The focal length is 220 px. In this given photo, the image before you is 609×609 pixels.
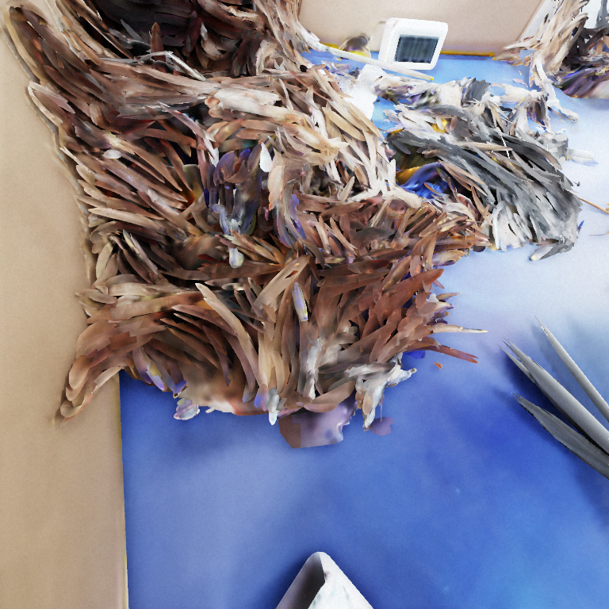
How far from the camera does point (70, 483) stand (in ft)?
0.325

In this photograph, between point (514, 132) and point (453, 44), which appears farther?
point (453, 44)

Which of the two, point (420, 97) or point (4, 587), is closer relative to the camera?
point (4, 587)

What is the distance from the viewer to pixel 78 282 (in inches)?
5.36

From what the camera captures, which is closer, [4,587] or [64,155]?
[4,587]

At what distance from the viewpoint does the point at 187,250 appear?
0.155 meters

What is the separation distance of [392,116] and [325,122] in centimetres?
17.4

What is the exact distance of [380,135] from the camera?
0.637ft

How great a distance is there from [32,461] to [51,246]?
107 mm

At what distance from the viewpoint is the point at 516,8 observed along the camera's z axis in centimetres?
35.7

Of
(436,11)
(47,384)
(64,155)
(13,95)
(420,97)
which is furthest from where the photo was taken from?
(436,11)

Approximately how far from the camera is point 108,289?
141mm

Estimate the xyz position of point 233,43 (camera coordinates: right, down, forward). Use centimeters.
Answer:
(-7.9, -28.9, 24.5)

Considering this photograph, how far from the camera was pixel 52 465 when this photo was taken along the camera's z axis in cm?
9.4

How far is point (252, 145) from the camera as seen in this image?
0.504 feet

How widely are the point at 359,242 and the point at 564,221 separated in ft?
0.754

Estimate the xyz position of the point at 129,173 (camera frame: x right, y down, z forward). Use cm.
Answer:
(-12.8, -9.6, 16.1)

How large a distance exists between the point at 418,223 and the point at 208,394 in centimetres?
20.8

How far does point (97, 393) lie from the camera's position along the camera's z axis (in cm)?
12.7

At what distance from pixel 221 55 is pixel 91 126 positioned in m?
0.184

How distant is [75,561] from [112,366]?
8.4 centimetres

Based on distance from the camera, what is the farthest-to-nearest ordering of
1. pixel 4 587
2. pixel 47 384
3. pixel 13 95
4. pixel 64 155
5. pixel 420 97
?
pixel 420 97
pixel 64 155
pixel 13 95
pixel 47 384
pixel 4 587

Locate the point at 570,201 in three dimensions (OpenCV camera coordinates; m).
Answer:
(0.268, -0.104, 0.222)
